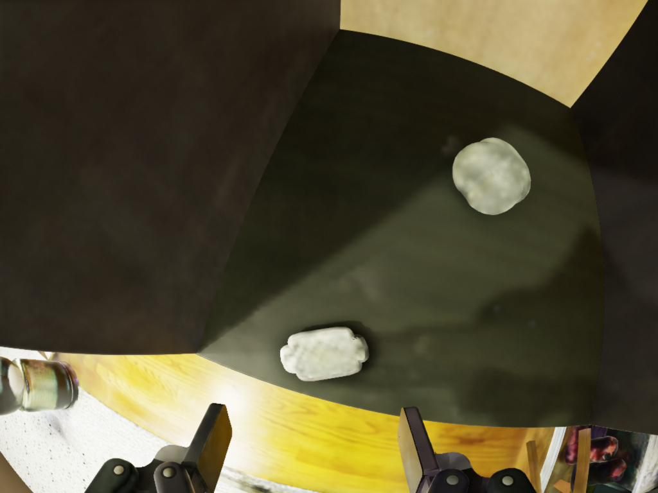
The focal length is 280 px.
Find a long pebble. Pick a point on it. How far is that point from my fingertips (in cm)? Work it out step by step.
Where the fingertips would meet: pixel (314, 410), depth ≈ 11.7 cm
Long pebble: pixel (308, 361), depth ≈ 15.6 cm
Forward = object depth − fingertip depth = 15.6 − 11.7 = 3.9 cm
Right of the fingertips ≈ -0.5 cm
Down from the fingertips ≈ -0.9 cm
Straight-line distance = √(forward² + right² + down²) = √(3.9² + (-0.5)² + (-0.9)²) = 4.0 cm
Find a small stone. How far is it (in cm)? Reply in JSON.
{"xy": [484, 178], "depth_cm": 17.9}
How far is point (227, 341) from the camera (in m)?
0.175
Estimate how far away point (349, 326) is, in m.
0.179
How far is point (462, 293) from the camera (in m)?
0.185
